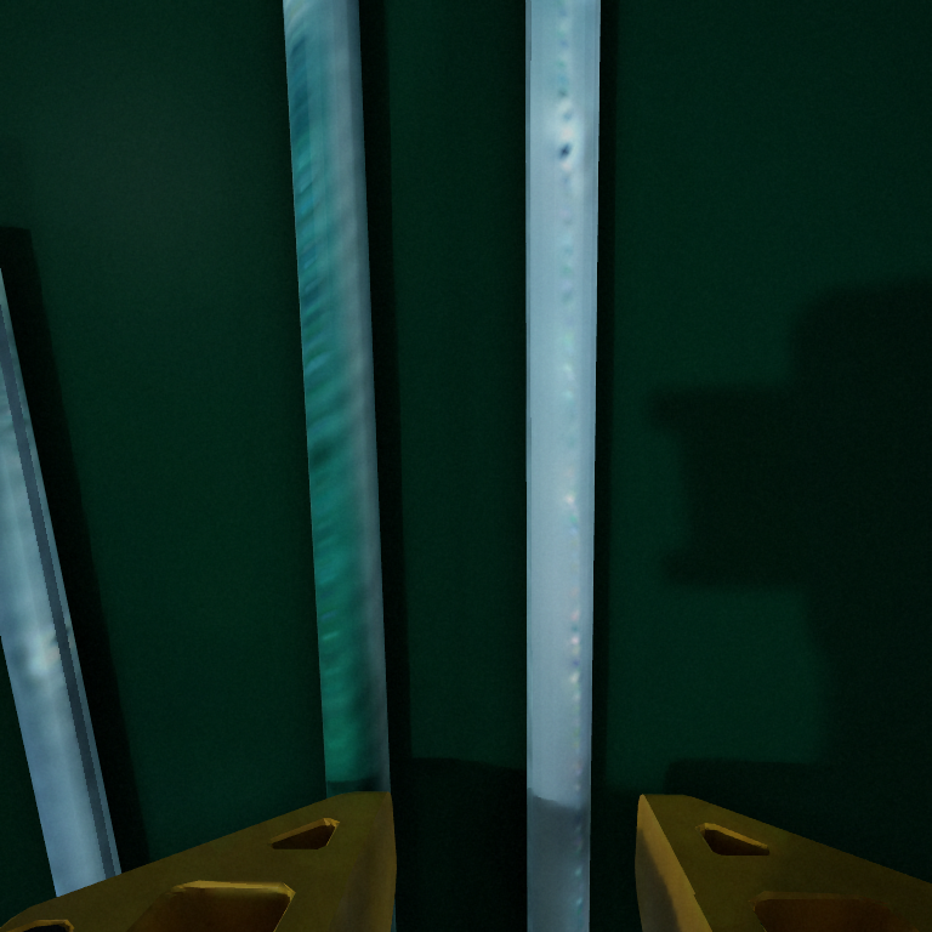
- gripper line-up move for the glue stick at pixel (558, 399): Right by 4 mm, up by 46 mm
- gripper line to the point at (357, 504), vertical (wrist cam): Up by 34 mm
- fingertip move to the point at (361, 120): Left by 16 mm, up by 72 mm, forward by 22 mm
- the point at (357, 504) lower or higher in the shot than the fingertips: Higher
